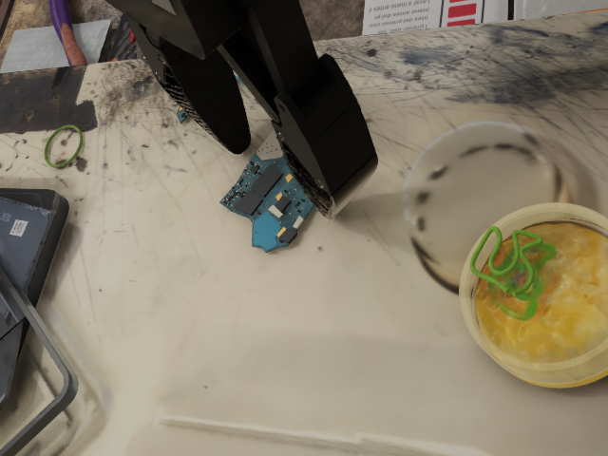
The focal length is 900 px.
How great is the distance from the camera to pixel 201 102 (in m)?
0.421

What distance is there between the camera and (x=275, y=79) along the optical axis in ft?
1.079

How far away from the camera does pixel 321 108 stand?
1.103ft

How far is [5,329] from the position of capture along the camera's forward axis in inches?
18.29

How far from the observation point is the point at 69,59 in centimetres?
65.0

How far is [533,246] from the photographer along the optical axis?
1.112ft

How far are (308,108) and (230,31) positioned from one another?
0.141 ft

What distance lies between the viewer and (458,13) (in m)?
0.527

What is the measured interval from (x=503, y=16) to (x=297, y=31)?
234mm

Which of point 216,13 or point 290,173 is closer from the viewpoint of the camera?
point 216,13

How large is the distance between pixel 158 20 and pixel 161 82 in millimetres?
110

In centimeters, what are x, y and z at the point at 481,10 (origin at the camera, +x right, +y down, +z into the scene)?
(10.2, -12.5, 52.1)

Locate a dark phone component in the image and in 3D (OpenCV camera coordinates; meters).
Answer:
(20, 223), at (-0.154, -0.002, 0.491)

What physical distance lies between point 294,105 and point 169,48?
3.66 inches

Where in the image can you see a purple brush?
[56, 10]

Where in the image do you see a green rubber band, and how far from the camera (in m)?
[501, 274], 0.337 m

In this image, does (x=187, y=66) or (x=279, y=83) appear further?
(x=187, y=66)

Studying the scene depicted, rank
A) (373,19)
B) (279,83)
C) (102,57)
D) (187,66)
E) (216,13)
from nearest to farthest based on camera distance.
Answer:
(216,13) < (279,83) < (187,66) < (373,19) < (102,57)

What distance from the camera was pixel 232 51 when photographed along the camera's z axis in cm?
33.3

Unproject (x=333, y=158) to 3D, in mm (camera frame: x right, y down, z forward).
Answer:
(12, -27, 350)
